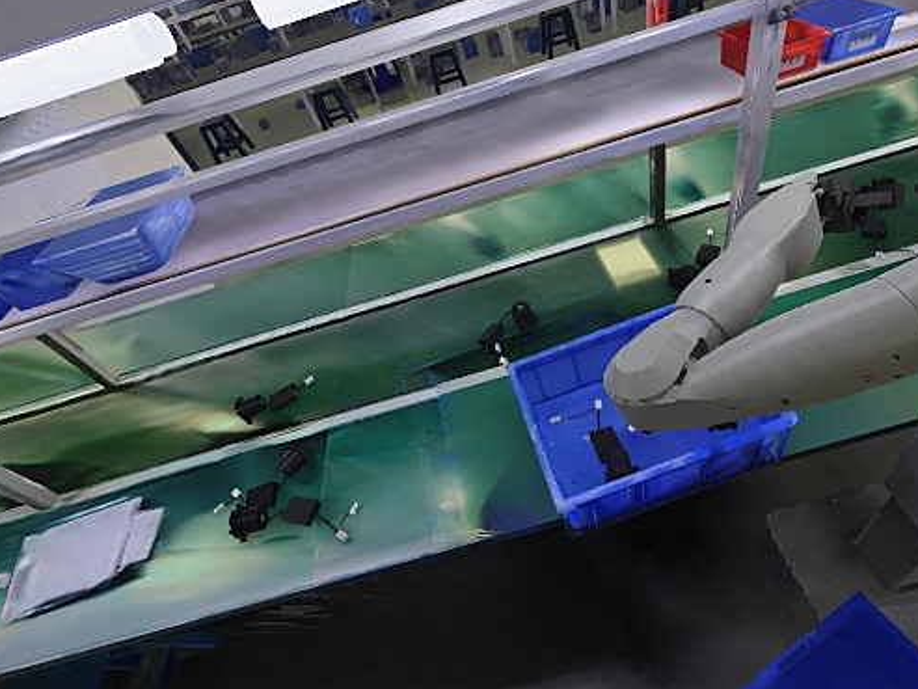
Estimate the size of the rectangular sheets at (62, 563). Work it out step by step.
True size ≈ 38.6 cm
Opposite edges: (11, 582), (157, 530)
Size in pixels = sqrt((157 - 11)^2 + (582 - 530)^2) = 155 px
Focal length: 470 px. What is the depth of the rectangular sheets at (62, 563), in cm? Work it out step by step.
Distance = focal length * true size / size in pixels = 470 * 38.6 / 155 = 117.0 cm
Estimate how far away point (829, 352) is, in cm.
50.9
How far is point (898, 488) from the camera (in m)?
1.01
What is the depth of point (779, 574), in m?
1.37
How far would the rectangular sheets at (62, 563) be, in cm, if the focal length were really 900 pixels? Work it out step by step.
Distance = focal length * true size / size in pixels = 900 * 38.6 / 155 = 224.1 cm
